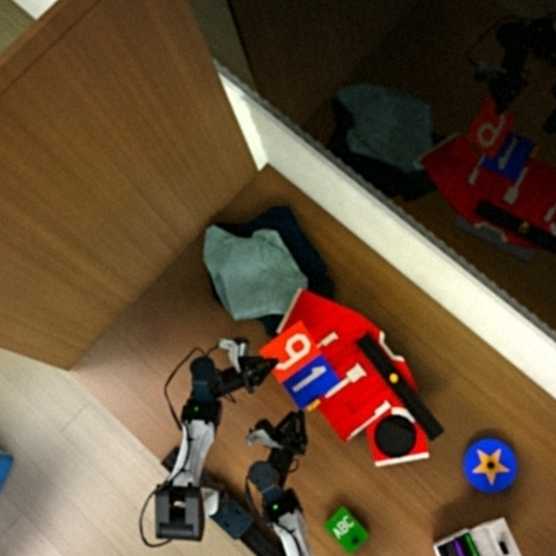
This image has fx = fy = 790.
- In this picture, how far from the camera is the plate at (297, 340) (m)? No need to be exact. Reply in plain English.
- The plate at (297, 340) is at a depth of 1.9 meters.
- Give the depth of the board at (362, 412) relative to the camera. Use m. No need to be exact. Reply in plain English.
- The photo places the board at (362, 412) at a depth of 2.0 meters.
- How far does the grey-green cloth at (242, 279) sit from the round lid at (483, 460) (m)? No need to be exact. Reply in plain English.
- The distance separating the round lid at (483, 460) and the grey-green cloth at (242, 279) is roughly 0.8 meters.
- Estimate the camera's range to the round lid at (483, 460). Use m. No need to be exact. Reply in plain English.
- The depth at the round lid at (483, 460) is 2.0 meters.
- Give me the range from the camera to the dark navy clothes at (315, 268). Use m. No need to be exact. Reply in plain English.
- The range from the camera to the dark navy clothes at (315, 268) is 2.2 meters.
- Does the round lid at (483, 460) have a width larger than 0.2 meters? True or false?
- False
